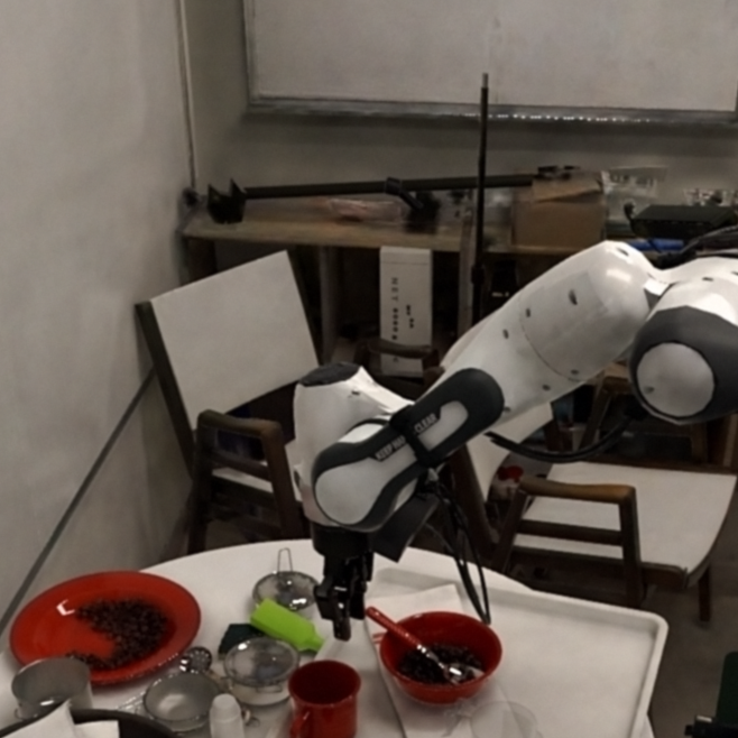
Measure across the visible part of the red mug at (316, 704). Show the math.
Physical size ≈ 8.0 cm
Endpoints: (293, 704), (357, 704)
Apparent size = 357 - 293 = 64 px
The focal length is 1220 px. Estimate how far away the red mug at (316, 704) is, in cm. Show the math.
Distance = focal length × physical size / apparent size = 1220 × 8.0 / 64 = 152.5 cm
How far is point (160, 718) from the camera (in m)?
1.521
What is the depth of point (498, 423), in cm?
119.3
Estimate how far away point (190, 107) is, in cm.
303.8
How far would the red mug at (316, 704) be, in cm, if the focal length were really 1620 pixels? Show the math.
Distance = focal length × physical size / apparent size = 1620 × 8.0 / 64 = 202.5 cm
